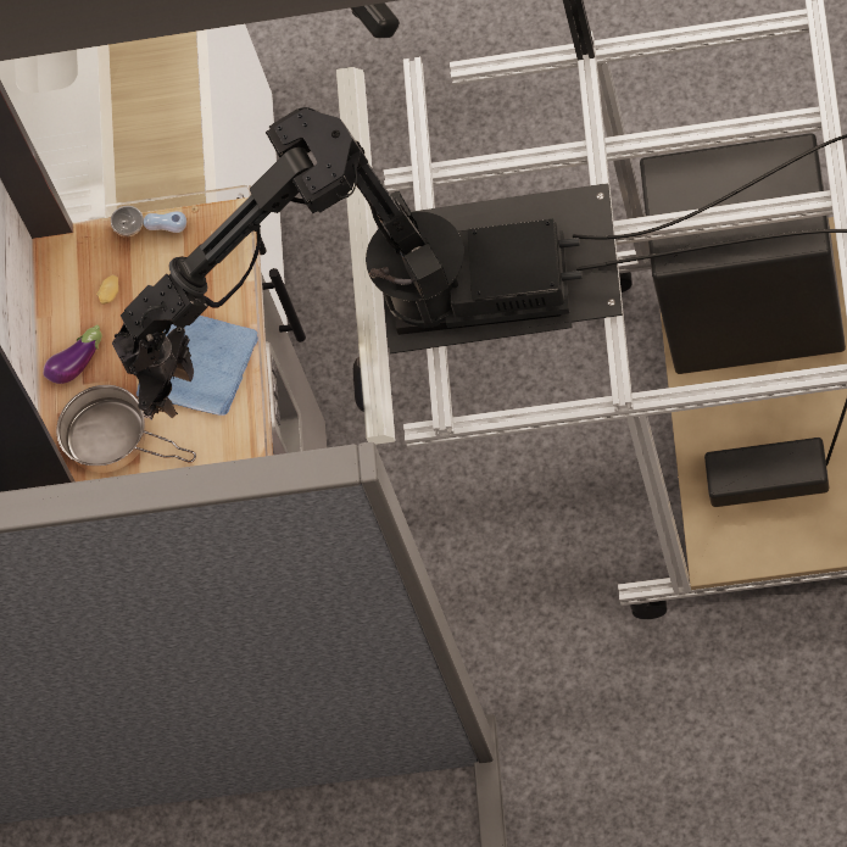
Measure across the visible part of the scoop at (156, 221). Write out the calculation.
Physical span: about 8.7 cm
Edges: (110, 221), (186, 221)
Apparent span = 186 - 110 = 76 px
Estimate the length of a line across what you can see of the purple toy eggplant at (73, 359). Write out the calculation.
Physical span: about 7.4 cm
Edges: (47, 379), (100, 339)
Apparent span = sqrt((100 - 47)^2 + (379 - 339)^2) = 66 px
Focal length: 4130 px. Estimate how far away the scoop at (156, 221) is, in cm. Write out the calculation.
Depth = focal length * physical span / apparent span = 4130 * 8.7 / 76 = 472.8 cm
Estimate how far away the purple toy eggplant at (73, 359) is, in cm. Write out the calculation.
Depth = focal length * physical span / apparent span = 4130 * 7.4 / 66 = 463.1 cm
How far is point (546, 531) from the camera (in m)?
5.014
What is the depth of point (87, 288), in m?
4.589
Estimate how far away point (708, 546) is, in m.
4.868
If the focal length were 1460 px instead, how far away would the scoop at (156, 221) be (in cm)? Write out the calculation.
Depth = focal length * physical span / apparent span = 1460 * 8.7 / 76 = 167.1 cm
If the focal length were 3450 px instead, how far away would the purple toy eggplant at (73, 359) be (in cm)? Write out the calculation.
Depth = focal length * physical span / apparent span = 3450 * 7.4 / 66 = 386.8 cm
